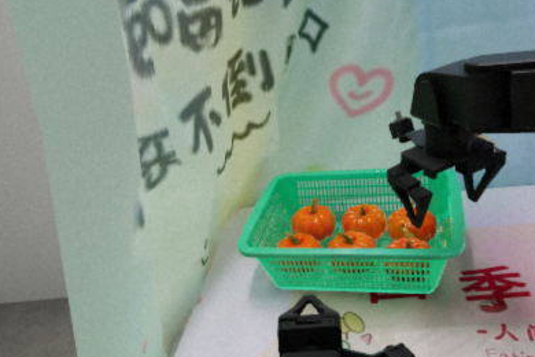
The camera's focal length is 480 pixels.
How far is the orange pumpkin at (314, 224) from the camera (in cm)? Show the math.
Actual span ~ 8.0 cm
Opposite edges: (299, 208), (327, 237)
Span in the image = sqrt((327 - 299)**2 + (237 - 208)**2) = 40 px
Distance from the camera = focal length * actual span / span in the image = 480 * 8.0 / 40 = 96.0 cm
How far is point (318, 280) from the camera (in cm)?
79.7
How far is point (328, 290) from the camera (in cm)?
81.2
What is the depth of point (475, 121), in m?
0.527
